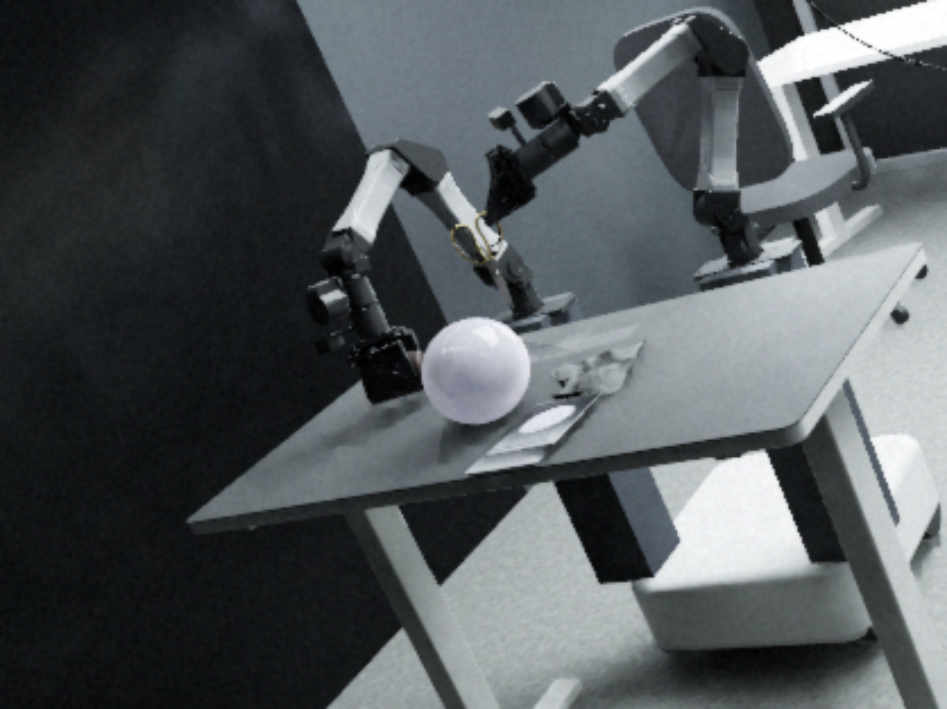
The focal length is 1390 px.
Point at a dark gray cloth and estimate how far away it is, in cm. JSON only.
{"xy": [599, 374], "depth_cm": 213.9}
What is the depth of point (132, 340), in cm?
317.0
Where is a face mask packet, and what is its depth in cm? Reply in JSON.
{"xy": [542, 424], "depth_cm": 206.4}
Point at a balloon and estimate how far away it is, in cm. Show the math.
Pixel: (483, 361)
Endpoints: (448, 326), (507, 414)
Apparent size = sqrt((507 - 448)^2 + (414 - 326)^2) = 106 px
Actual size ≈ 16.7 cm
Depth = focal length * actual size / apparent size = 1390 * 16.7 / 106 = 219.0 cm
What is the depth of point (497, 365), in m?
2.16
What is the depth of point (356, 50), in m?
3.93
